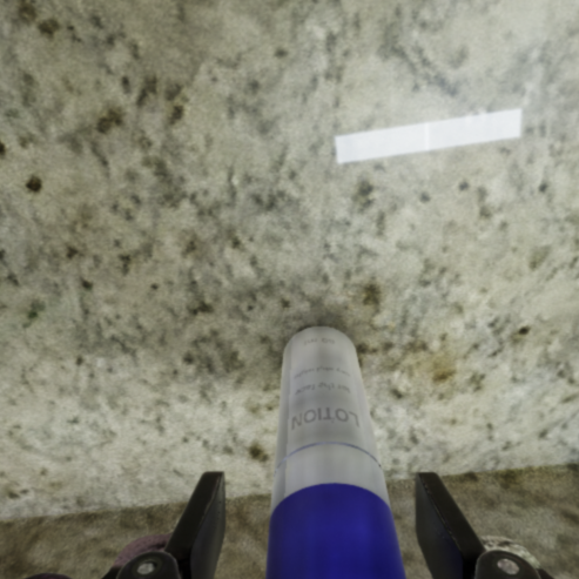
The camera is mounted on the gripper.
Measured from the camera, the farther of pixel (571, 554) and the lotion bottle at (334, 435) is pixel (571, 554).
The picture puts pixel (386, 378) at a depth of eight inches.
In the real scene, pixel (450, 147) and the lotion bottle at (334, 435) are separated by five inches, point to point.
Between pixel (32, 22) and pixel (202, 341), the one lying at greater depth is pixel (202, 341).
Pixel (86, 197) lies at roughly six inches from the camera.
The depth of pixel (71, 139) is six inches.
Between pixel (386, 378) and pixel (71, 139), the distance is seven inches.
